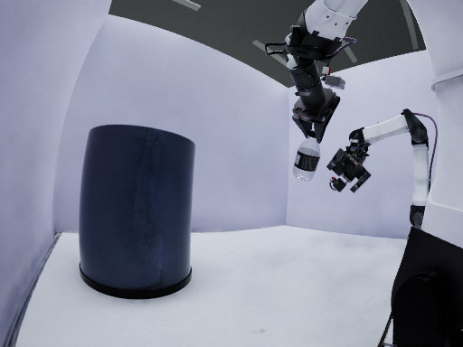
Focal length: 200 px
How much is the width of the small clear plastic bottle @ (310, 157)?
Answer:
The physical width of the small clear plastic bottle @ (310, 157) comes out to 5.7 centimetres.
Find the depth of the dark bin @ (126, 247).
Answer:
Judging by eye, the dark bin @ (126, 247) is 24.3 centimetres from the camera.
Guess how far the small clear plastic bottle @ (310, 157) is from the lens.
Answer:
From where the picture was taken, the small clear plastic bottle @ (310, 157) is about 45.4 centimetres away.
